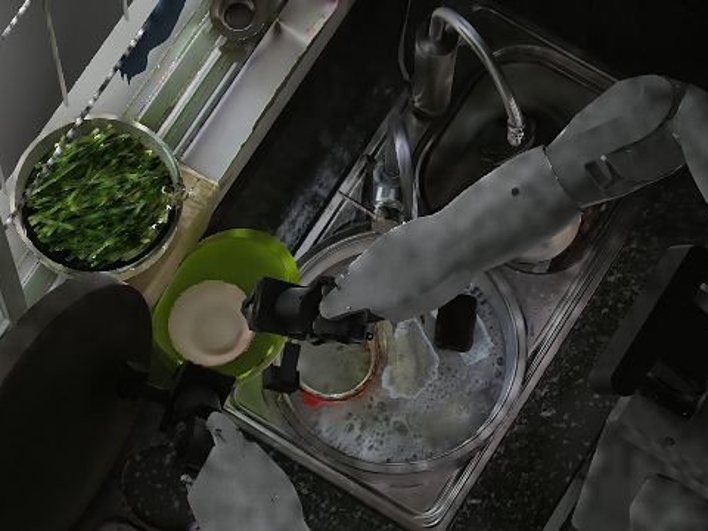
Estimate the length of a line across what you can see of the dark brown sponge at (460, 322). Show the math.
Physical size ≈ 5.1 cm
Opposite edges: (436, 319), (474, 324)
Size in the image = √((474 - 436)² + (324 - 319)²) = 38 px
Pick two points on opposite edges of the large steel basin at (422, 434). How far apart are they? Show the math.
Physical size ≈ 32.4 cm
Opposite edges: (309, 445), (526, 337)
Size in the image = √((526 - 309)² + (445 - 337)²) = 242 px
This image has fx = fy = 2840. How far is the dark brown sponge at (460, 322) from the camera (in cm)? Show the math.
Distance from the camera = focal length · physical size / size in the image = 2840 · 5.1 / 38 = 381.2 cm
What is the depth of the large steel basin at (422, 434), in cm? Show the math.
Distance from the camera = focal length · physical size / size in the image = 2840 · 32.4 / 242 = 380.2 cm
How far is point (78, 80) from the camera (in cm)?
376.3
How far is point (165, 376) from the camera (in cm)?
377.4
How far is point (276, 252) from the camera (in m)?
3.71
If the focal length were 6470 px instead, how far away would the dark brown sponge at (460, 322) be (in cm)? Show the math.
Distance from the camera = focal length · physical size / size in the image = 6470 · 5.1 / 38 = 868.3 cm
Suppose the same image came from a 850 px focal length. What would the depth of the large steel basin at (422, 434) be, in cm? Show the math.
Distance from the camera = focal length · physical size / size in the image = 850 · 32.4 / 242 = 113.8 cm
